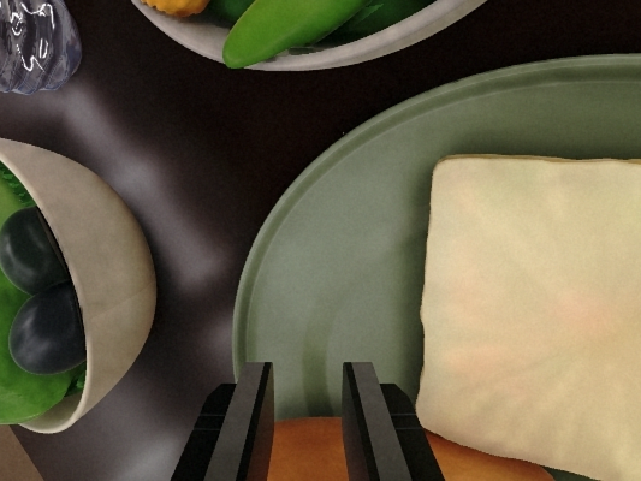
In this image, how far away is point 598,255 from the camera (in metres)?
0.116

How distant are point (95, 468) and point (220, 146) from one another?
320 millimetres

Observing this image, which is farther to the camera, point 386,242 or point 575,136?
point 386,242

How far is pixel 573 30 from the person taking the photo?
4.91 inches

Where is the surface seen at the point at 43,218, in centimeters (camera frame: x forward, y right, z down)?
(16.3, -12.2, -1.0)

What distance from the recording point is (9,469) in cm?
60.5

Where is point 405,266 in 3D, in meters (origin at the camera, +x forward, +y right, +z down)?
(0.161, 0.036, 0.011)

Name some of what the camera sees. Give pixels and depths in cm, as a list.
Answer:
- dark toy food (39, 248): 14.9 cm
- toy eggplant (39, 331): 15.9 cm
- white bowl (434, 23): 8.6 cm

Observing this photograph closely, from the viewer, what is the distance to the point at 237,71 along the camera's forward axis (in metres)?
0.180

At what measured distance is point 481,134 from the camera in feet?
0.436

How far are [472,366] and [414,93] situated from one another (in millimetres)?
106

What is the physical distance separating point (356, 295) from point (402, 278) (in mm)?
23

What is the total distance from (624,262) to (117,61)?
0.820ft

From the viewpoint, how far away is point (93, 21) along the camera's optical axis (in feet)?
0.697

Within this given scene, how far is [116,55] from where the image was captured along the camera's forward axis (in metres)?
0.211

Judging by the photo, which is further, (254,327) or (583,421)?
(254,327)

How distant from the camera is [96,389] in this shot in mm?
186

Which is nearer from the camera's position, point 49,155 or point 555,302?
point 555,302
